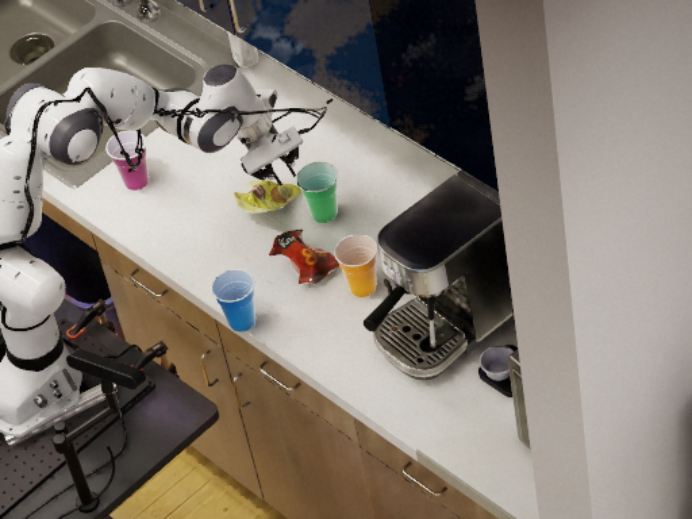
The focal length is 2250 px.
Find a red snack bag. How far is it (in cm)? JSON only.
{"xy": [325, 261], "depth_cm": 483.6}
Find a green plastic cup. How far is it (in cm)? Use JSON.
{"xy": [319, 185], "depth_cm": 496.7}
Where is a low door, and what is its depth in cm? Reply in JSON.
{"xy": [325, 457], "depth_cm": 496.9}
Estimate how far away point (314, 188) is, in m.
4.967
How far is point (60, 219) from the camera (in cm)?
529.8
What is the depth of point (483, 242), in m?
4.484
